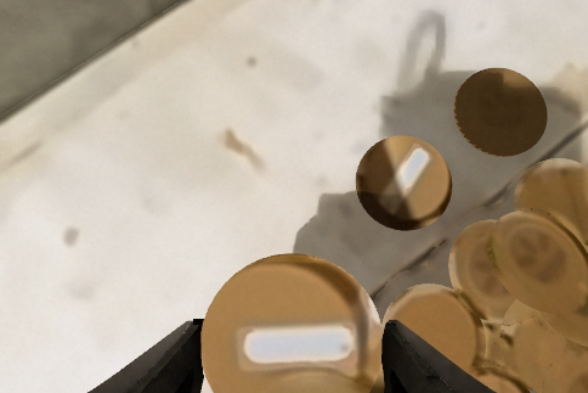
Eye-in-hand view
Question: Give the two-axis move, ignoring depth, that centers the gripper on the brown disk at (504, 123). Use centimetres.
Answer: The move is 12.3 centimetres to the right and 4.6 centimetres up.

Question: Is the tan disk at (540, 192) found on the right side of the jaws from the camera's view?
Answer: Yep

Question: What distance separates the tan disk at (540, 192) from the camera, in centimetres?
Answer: The camera is 17.9 centimetres from the tan disk at (540, 192).

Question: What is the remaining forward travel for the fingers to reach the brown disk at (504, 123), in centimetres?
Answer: Something like 12.0 centimetres.

